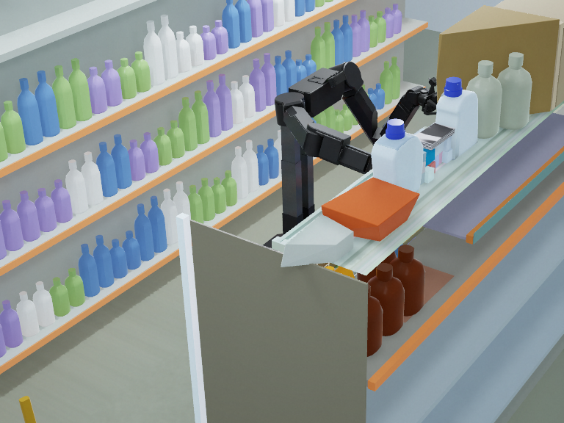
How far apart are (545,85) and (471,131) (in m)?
0.428

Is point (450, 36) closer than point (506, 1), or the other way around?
point (450, 36)

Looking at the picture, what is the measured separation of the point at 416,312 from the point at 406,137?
22.97 inches

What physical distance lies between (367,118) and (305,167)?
348mm

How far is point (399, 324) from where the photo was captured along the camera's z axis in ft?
10.696

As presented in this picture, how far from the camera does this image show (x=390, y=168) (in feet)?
10.310

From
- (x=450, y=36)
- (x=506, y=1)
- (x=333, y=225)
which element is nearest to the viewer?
(x=333, y=225)

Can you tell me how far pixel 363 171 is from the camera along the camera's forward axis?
148.74 inches

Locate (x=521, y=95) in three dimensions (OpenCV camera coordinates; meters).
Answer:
(0.835, -0.404, 3.616)

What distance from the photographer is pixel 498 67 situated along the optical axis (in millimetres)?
3662

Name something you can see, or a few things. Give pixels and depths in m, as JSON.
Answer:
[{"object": "grey-green bottles", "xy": [508, 89], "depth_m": 3.616}, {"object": "pale grey container", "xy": [316, 236], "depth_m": 2.961}, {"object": "orange container", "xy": [362, 213], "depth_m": 3.007}, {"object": "white plastic jug", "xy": [459, 112], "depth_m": 3.405}]

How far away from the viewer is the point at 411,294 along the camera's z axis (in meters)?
3.298

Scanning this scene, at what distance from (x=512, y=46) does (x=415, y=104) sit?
781 millimetres

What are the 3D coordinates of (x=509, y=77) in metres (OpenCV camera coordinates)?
(0.792, -0.467, 3.609)

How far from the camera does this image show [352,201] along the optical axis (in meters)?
3.065

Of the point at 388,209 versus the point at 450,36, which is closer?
the point at 388,209

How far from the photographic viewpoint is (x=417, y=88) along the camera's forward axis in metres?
4.372

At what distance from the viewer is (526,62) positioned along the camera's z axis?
144.99 inches
